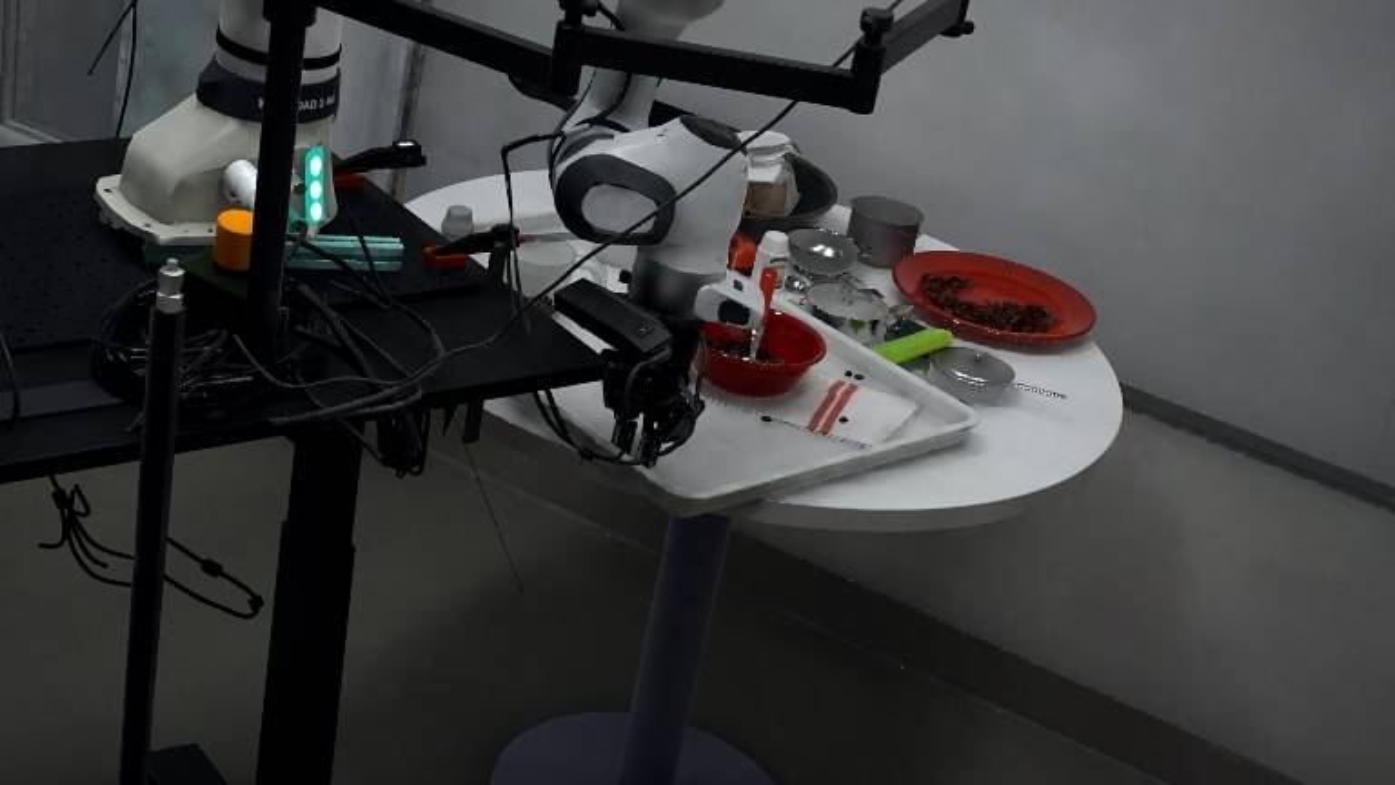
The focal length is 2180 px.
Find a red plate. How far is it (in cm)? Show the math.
Position in the image: (1027, 282)
Edge pixels: (892, 271), (1095, 321)
Apparent size = √((1095 - 892)² + (321 - 271)²) = 209 px
True size ≈ 26.0 cm
Depth = focal length · true size / apparent size = 2180 · 26.0 / 209 = 271.2 cm
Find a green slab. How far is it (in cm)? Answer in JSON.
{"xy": [912, 349], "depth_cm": 251.1}
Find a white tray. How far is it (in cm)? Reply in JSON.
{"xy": [714, 460], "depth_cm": 222.4}
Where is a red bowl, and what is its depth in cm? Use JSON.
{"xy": [776, 337], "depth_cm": 244.6}
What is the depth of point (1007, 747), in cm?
319.1
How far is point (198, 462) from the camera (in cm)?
349.8
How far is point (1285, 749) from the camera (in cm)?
306.6
